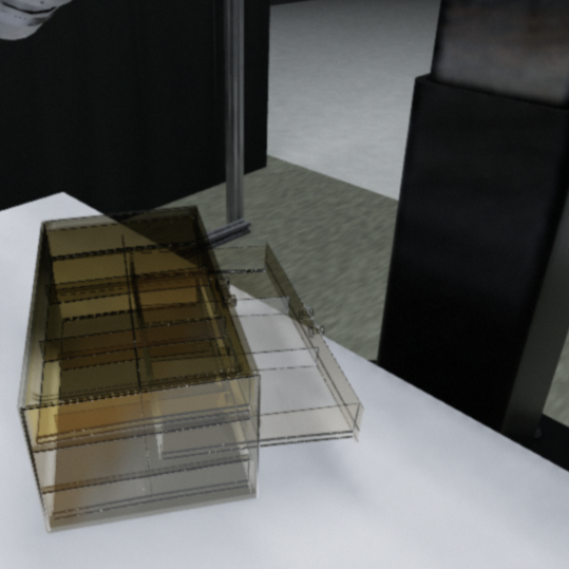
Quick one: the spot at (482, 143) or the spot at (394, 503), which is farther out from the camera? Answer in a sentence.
That would be the spot at (482, 143).
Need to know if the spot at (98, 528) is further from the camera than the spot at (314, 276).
No.
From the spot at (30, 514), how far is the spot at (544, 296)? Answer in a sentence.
It comes to 17.0 in.
